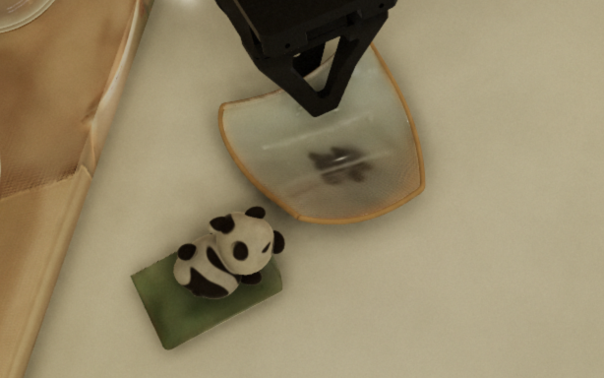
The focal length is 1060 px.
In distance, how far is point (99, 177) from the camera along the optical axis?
569 mm

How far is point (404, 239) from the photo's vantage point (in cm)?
55.5

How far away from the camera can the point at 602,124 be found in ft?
1.889

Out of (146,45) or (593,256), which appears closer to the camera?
(593,256)

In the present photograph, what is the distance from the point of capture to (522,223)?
0.557m

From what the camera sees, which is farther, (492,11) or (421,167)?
(492,11)

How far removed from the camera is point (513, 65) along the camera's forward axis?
0.588 meters

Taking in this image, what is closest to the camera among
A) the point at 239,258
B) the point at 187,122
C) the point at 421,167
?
the point at 239,258

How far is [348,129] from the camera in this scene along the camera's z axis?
0.568 m

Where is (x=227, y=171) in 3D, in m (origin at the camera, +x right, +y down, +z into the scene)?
(-0.040, -0.009, 0.569)

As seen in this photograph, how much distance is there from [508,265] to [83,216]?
0.736ft

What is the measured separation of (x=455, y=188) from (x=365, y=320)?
0.087 m

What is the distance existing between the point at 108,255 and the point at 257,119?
0.345 ft

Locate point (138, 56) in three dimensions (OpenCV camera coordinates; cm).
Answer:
(-9.2, -7.4, 59.3)

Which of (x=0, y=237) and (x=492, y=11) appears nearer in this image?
(x=0, y=237)

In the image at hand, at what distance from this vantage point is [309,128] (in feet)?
1.857

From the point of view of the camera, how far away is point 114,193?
0.565 metres

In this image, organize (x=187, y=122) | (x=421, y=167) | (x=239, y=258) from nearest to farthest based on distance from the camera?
(x=239, y=258)
(x=421, y=167)
(x=187, y=122)

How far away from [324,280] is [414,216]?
59 millimetres

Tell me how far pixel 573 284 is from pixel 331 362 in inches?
5.16

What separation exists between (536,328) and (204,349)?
169 mm

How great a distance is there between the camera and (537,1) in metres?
0.602

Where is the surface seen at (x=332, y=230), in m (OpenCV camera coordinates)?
(0.016, 0.022, 0.557)
